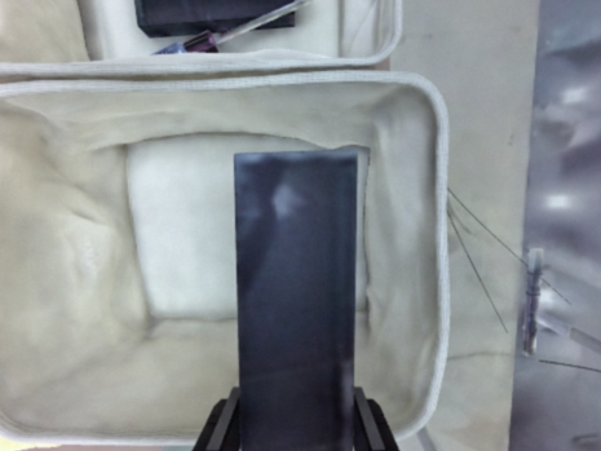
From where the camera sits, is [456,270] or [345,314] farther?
[456,270]

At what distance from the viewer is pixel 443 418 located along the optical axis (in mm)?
1394

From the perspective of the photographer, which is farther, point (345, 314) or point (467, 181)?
point (467, 181)

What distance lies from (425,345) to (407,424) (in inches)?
1.98

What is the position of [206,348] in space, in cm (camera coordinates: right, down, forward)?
(-10.1, 13.1, 24.9)

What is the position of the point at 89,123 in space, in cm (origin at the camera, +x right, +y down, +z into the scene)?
(-16.4, -8.0, 17.4)

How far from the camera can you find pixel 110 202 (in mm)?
237

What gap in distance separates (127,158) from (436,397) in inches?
13.65

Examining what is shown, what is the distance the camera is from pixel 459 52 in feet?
3.51

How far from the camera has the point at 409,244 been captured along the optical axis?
20.3cm

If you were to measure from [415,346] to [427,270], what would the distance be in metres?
0.06

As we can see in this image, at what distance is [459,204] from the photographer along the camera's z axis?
1.19m

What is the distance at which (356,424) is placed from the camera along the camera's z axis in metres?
0.11

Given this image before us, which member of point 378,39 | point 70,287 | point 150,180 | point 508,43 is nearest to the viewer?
point 378,39

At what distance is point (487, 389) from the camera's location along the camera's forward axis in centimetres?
137.2

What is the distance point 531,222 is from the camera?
1218mm

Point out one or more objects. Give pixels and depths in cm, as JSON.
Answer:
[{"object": "screwdriver", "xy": [194, 47], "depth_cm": 21.0}, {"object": "black bar", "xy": [310, 259], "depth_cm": 10.3}]

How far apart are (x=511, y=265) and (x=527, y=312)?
0.27 metres
